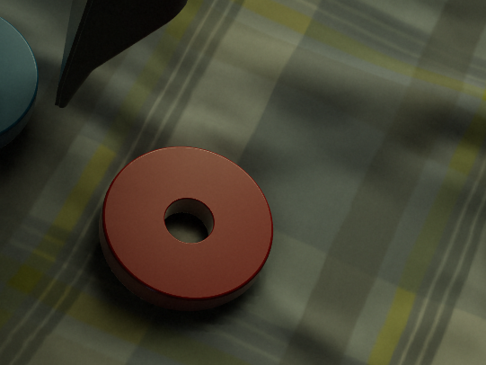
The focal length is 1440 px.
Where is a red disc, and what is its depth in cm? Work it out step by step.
Pixel: (168, 283)
Edge pixels: (103, 201), (268, 256)
Apparent size = sqrt((268 - 103)**2 + (256 - 201)**2) = 174 px
True size ~ 4.5 cm
Depth = focal length * true size / apparent size = 1440 * 4.5 / 174 = 37.2 cm
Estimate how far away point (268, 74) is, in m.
0.41
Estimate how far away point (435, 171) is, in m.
0.41
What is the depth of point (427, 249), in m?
0.40
